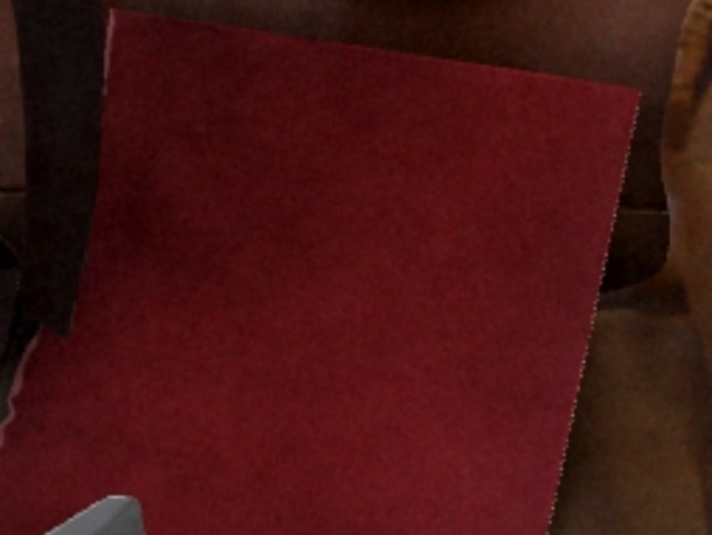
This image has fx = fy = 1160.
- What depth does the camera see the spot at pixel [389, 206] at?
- Roughly 27.9 cm from the viewpoint.
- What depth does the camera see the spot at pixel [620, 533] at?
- Roughly 25.8 cm from the viewpoint.
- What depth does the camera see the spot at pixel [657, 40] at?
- Roughly 28.9 cm from the viewpoint.
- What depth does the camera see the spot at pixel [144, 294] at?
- Roughly 30.3 cm from the viewpoint.
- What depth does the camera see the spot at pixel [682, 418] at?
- Roughly 25.6 cm from the viewpoint.
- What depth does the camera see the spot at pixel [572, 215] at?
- Roughly 26.1 cm from the viewpoint.
